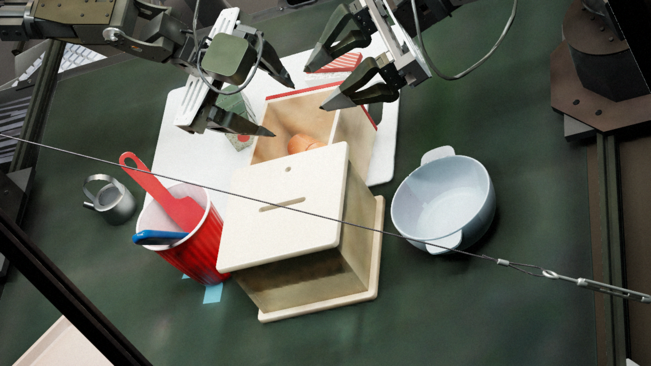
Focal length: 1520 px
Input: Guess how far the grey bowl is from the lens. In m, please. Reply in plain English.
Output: Roughly 1.73 m from the viewpoint.
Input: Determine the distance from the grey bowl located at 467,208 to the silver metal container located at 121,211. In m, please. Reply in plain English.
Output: That's roughly 0.50 m.
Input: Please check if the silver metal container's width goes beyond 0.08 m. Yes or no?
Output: no
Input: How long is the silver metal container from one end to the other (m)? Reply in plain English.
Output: Roughly 0.08 m at its longest.
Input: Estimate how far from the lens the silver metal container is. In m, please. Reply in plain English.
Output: The camera is 1.98 m from the silver metal container.
